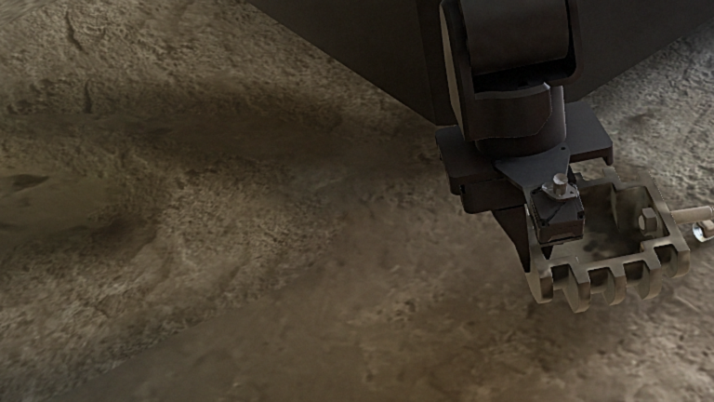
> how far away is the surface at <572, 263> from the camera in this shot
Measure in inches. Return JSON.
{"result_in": 25.4}
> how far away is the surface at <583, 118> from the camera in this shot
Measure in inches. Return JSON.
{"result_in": 25.1}
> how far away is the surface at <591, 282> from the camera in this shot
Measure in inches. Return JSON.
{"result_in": 25.5}
